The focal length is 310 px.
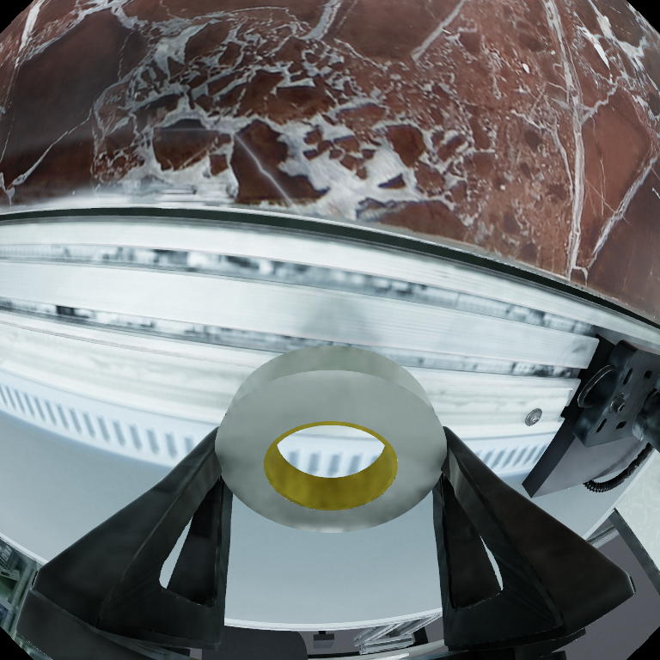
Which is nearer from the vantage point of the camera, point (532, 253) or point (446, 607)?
point (446, 607)

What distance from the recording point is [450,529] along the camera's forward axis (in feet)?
0.252

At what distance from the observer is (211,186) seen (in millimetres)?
97

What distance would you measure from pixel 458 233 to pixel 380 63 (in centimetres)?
7.5

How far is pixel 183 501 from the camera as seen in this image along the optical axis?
6.1 cm

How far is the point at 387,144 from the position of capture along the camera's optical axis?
97mm

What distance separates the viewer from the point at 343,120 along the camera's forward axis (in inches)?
3.62

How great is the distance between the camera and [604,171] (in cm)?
10.1

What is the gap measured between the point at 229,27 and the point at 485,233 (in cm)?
13.5

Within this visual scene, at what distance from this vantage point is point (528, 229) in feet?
0.370

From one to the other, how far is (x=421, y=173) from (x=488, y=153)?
0.109 ft

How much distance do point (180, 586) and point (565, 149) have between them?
0.776 ft

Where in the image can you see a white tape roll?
[392, 404]

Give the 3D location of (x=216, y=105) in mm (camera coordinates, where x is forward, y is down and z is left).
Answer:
(85, -82, 41)

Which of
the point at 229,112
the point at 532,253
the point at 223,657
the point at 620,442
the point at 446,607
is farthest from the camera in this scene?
the point at 223,657

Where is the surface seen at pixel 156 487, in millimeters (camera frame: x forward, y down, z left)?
(62, 40, 44)

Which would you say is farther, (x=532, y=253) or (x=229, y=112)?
(x=532, y=253)

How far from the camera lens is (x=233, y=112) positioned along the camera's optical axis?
0.087 m
